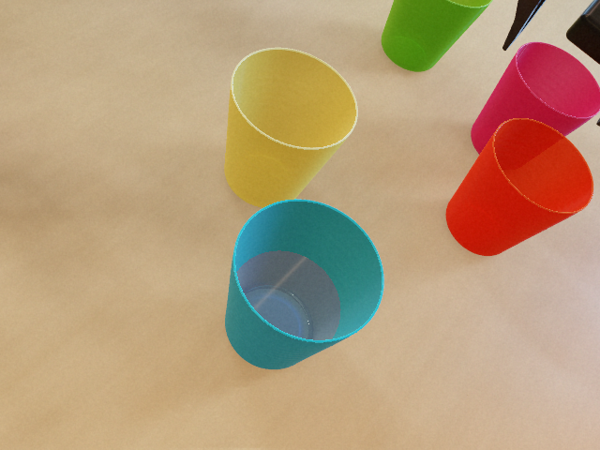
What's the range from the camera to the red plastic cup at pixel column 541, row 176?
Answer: 40.9cm or so.
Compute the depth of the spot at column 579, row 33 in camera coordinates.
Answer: Roughly 29.4cm from the viewpoint.
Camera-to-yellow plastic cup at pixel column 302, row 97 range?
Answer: I'd say 37.4cm.
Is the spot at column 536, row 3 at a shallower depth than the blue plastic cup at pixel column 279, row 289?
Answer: no
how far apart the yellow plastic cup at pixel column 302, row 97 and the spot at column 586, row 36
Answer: The distance is about 17.2cm.
